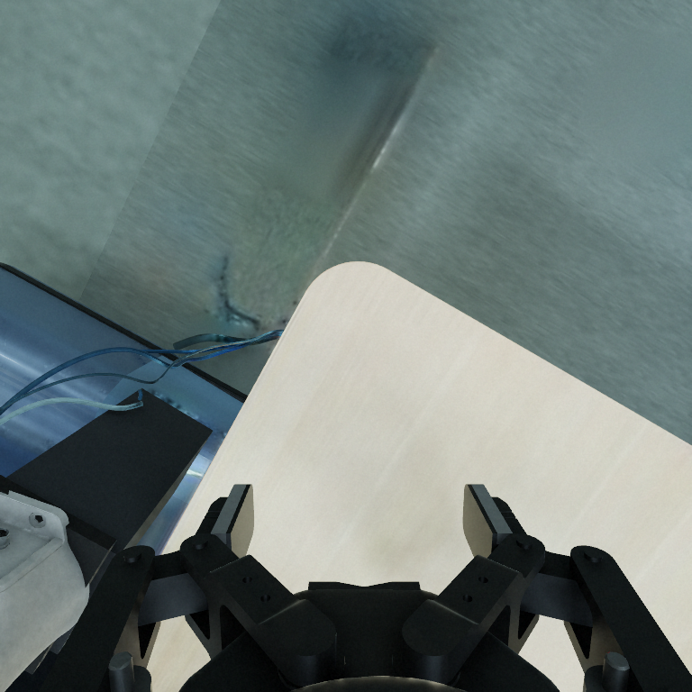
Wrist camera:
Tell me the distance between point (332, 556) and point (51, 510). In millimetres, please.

approximately 274 millimetres

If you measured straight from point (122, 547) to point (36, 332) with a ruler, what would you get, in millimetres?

approximately 503 millimetres

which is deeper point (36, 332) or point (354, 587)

point (36, 332)

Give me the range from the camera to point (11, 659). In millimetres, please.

approximately 390 millimetres

